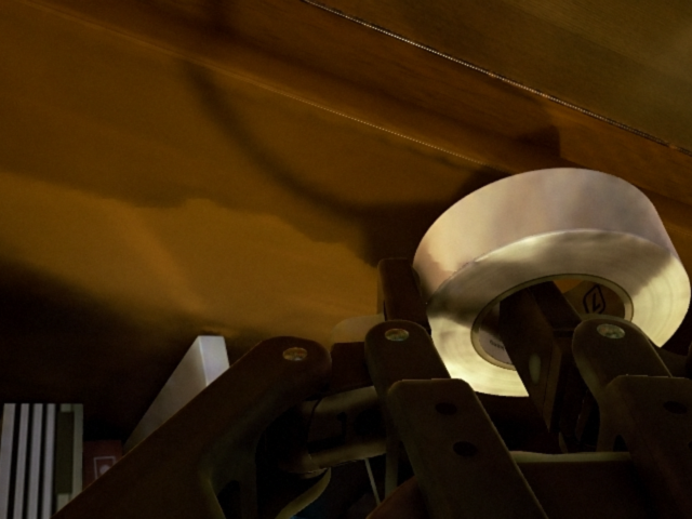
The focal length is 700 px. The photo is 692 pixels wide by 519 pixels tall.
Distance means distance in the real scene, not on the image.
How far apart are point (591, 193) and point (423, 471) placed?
0.267 feet

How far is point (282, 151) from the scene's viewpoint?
0.172 meters

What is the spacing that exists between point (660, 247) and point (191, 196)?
0.112m

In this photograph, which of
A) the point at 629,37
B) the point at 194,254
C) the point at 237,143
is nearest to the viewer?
the point at 237,143

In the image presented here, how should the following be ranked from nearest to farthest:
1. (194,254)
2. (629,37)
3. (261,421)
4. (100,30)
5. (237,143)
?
1. (261,421)
2. (100,30)
3. (237,143)
4. (194,254)
5. (629,37)

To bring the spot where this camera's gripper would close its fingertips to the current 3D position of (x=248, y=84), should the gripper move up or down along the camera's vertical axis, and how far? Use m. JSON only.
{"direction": "up", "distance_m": 0.047}

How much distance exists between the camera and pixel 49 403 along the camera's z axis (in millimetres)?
260

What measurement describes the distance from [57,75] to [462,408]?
11.6 centimetres

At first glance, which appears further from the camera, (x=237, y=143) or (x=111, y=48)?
(x=237, y=143)

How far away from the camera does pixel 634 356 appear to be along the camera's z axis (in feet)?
0.385

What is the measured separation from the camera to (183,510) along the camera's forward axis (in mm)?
82

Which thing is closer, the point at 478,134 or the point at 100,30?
the point at 100,30

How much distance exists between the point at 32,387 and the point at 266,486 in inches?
6.72

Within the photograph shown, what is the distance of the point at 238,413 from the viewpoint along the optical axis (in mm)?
101

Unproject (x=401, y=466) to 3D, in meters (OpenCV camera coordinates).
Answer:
(0.008, 0.030, 0.101)

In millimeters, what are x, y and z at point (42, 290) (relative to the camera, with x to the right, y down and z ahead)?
(-93, 9, 213)

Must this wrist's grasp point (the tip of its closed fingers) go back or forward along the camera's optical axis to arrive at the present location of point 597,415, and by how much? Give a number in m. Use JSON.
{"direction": "back", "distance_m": 0.044}

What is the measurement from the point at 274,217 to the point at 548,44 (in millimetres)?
91

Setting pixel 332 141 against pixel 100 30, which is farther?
pixel 332 141

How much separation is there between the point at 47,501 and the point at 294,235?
0.133m

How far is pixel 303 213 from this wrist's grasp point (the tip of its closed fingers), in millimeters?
47

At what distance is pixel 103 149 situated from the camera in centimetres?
17.0

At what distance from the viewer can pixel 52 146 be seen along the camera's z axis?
0.169 meters

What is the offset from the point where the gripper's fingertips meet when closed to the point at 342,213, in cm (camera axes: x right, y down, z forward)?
(-2.7, -2.0, 1.8)

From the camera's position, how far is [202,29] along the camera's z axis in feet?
0.525

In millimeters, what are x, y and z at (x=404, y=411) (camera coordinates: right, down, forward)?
(8, 21, 95)

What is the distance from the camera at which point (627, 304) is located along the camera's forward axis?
0.503 ft
